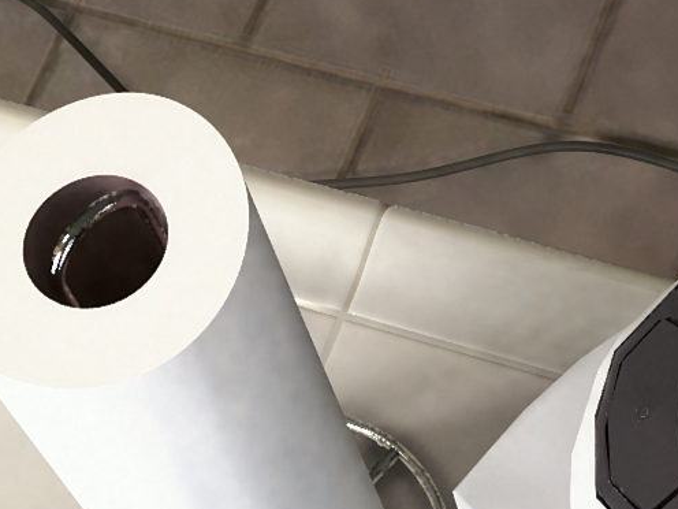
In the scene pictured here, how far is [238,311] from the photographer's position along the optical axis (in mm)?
676

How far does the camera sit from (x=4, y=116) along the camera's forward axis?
3.407ft

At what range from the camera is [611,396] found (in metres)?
0.43

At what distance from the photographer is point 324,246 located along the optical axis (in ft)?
3.23

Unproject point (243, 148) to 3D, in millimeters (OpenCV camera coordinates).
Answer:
(-83, -92, 2116)

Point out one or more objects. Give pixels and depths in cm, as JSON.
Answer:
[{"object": "metal paper towel holder", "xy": [432, 493], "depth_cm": 92.5}, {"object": "white paper towel roll", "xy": [133, 402], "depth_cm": 67.2}]

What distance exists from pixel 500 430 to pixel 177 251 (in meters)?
0.29

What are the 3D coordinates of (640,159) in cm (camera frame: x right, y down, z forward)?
(25.2, -7.9, 203.0)

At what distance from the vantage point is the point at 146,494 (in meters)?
0.73

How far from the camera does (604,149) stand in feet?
6.69

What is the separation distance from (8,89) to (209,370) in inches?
60.73

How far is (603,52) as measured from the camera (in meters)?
2.10

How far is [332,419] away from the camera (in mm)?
797

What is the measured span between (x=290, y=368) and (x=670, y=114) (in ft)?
4.48

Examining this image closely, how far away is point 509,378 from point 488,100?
116.2 centimetres
